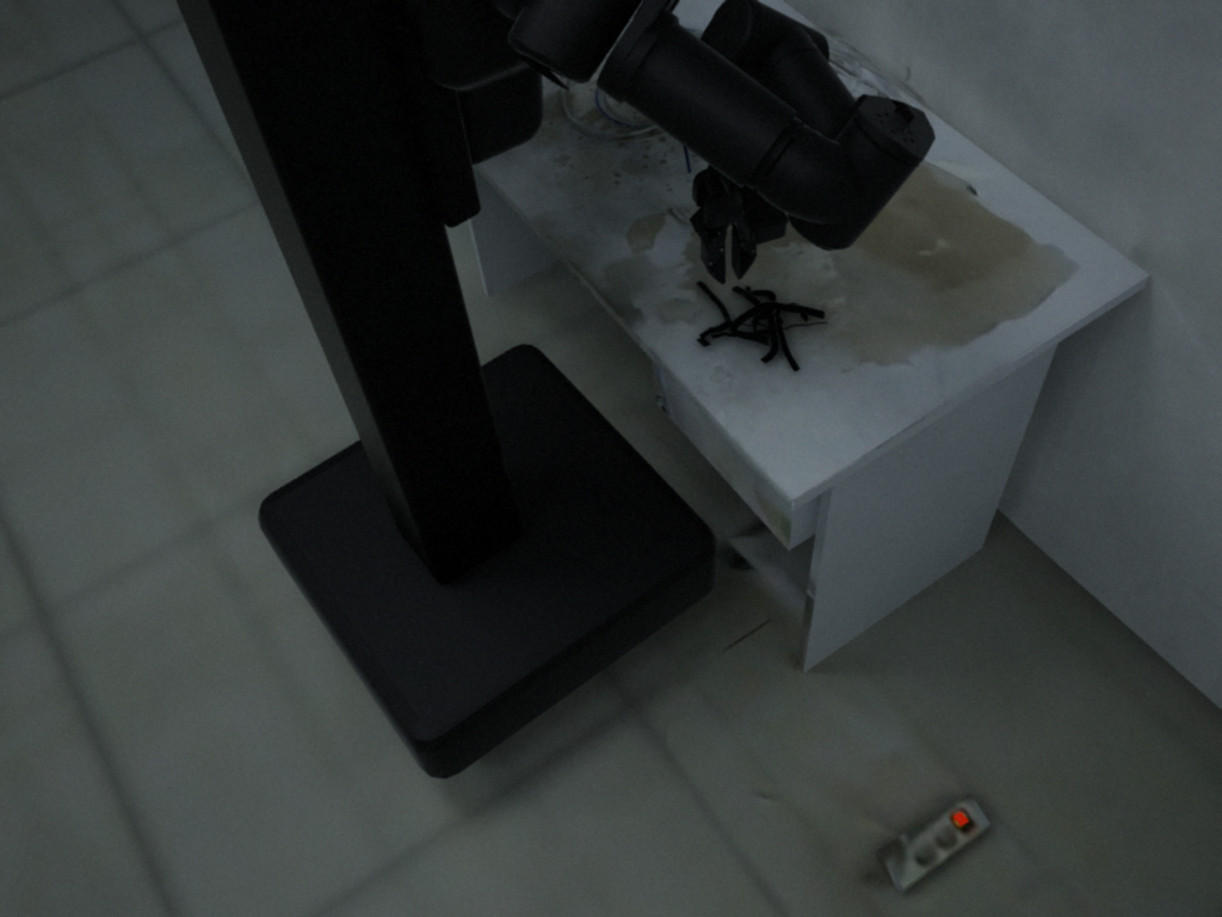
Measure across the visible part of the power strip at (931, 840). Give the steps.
Real span ≈ 18.5 cm
Endpoints: (886, 873), (979, 807)
Span in the image = √((979 − 886)² + (873 − 807)²) = 114 px
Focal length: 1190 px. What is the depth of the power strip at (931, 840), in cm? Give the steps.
Distance = focal length × real span ÷ span in the image = 1190 × 18.5 ÷ 114 = 193.1 cm
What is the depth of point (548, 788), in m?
1.994
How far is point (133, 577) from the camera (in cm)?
228.7
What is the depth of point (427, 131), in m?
1.257
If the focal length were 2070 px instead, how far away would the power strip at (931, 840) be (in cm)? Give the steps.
Distance = focal length × real span ÷ span in the image = 2070 × 18.5 ÷ 114 = 335.9 cm
